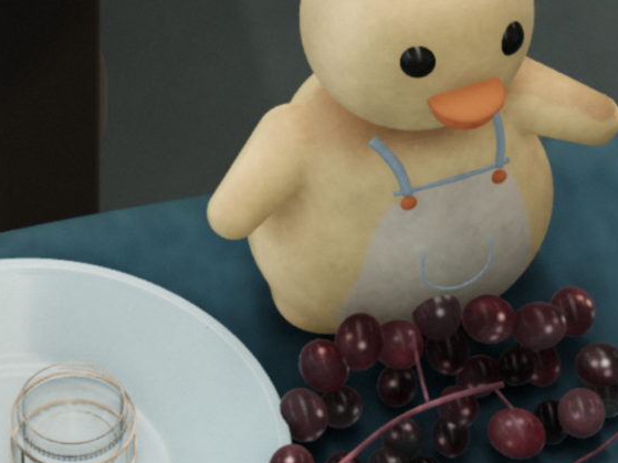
Distance from camera to the yellow plush toy at pixel (416,193): does it exceed 12 ft? -> no
Depth estimate for the spot at pixel (182,302), please. Measure in feet. -> 5.8 ft
From the yellow plush toy at pixel (416,193), how far is the spot at pixel (182,302), in feet? -> 0.4 ft
Tell me the distance from the viewpoint to the spot at pixel (181,443). Measure in feet. -> 5.7 ft
What depth would a depth sensor at the camera report for the spot at pixel (269,315), in feet? -> 5.9 ft
Find the distance between the spot at pixel (247,313) and the camera. Measure in feet. -> 5.9 ft
